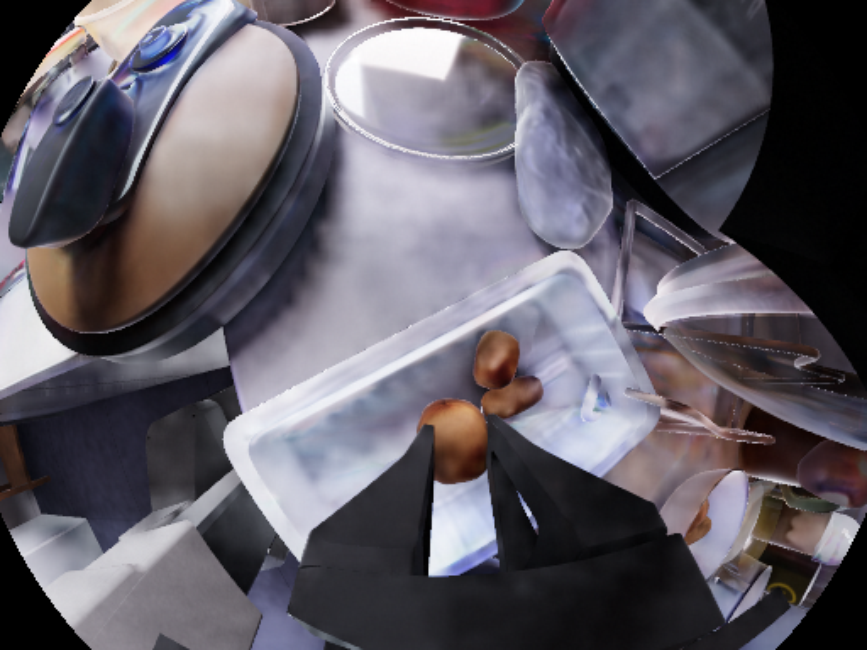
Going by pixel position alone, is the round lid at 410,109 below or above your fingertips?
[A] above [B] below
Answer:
A
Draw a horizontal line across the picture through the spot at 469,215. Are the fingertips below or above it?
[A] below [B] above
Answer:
A
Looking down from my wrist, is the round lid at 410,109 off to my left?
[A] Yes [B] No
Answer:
A
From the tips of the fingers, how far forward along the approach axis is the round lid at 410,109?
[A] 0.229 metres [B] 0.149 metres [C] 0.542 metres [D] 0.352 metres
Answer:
B
